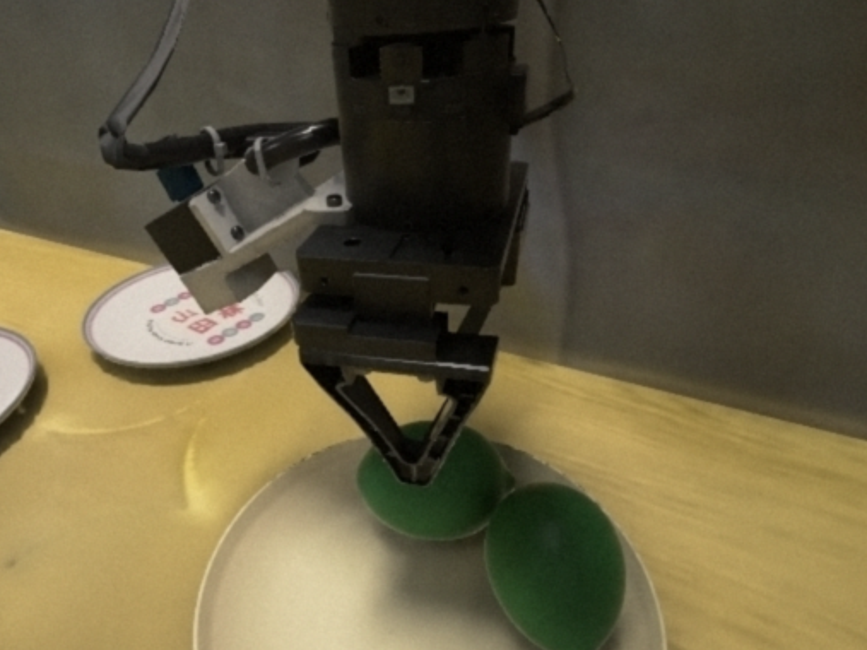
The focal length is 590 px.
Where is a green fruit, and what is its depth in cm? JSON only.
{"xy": [536, 527], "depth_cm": 23.8}
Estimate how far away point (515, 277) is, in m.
0.21
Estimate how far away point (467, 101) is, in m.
0.17
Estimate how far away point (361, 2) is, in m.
0.16
